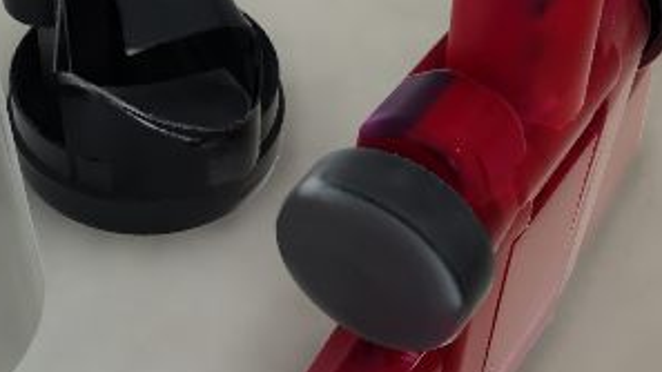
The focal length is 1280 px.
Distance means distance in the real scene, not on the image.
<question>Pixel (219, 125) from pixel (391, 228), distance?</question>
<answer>14.9 cm</answer>
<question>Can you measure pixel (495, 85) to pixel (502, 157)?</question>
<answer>1.9 cm</answer>
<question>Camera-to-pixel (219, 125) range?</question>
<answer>42.9 cm</answer>
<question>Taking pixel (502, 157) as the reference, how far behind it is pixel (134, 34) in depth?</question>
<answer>7.9 cm</answer>
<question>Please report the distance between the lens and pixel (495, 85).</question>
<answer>32.1 cm</answer>
